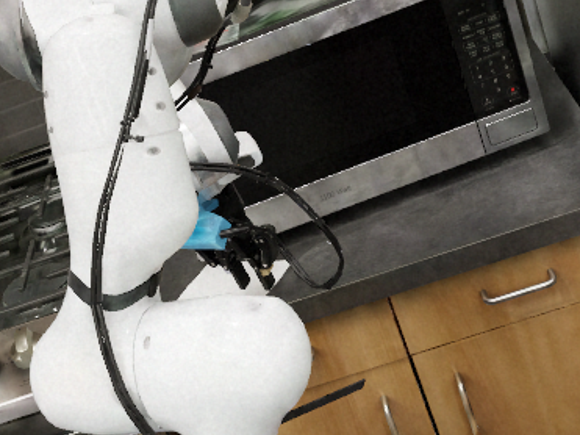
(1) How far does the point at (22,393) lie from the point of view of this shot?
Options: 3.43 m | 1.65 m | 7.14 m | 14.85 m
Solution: 1.65 m
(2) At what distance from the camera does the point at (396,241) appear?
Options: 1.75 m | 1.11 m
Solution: 1.75 m
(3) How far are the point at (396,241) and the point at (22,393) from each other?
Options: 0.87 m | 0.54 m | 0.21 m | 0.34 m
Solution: 0.54 m
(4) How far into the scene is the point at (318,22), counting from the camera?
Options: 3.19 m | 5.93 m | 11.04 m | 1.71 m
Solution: 1.71 m
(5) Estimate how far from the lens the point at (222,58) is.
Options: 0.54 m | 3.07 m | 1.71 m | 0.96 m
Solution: 1.71 m
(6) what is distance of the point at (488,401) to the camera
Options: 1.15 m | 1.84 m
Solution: 1.84 m
